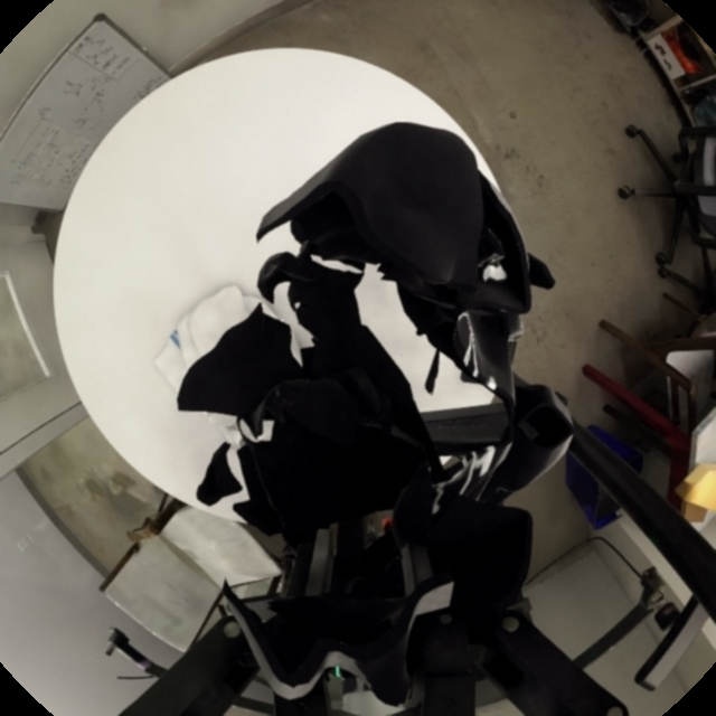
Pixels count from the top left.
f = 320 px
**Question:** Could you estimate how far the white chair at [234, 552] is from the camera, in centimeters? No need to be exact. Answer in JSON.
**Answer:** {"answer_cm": 100}

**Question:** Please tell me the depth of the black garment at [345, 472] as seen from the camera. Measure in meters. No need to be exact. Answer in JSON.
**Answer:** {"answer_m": 0.21}

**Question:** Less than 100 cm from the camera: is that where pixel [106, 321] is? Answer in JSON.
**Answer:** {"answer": true}

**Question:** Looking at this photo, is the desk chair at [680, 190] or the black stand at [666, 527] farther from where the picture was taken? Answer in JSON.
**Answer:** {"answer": "desk chair"}

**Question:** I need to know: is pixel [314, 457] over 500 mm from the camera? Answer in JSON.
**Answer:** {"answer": false}

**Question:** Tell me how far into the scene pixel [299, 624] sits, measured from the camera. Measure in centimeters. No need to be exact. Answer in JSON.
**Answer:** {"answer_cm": 6}

